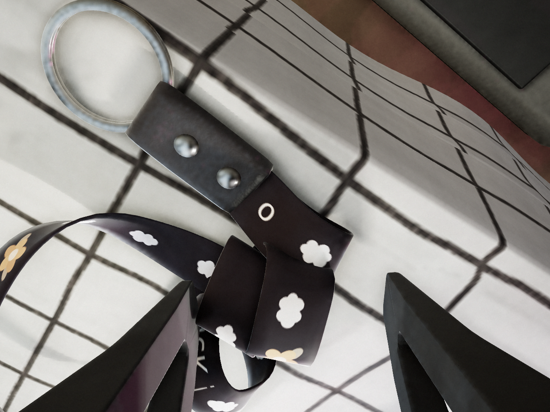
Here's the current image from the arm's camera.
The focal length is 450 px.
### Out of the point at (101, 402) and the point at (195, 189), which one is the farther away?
point at (195, 189)

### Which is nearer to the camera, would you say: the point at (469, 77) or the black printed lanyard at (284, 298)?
black printed lanyard at (284, 298)

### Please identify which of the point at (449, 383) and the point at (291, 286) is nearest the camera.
point at (449, 383)

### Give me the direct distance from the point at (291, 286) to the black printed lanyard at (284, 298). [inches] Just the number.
0.1

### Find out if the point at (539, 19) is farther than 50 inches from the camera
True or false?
False.

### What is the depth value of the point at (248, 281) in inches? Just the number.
4.3

